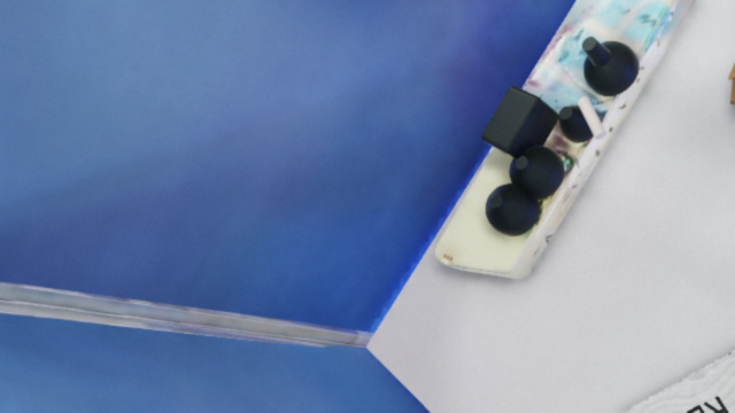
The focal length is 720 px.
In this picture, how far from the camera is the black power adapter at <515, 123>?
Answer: 53.7 centimeters.
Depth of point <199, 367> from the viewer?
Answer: 47.5 centimeters.
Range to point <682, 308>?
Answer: 50.7 centimeters.
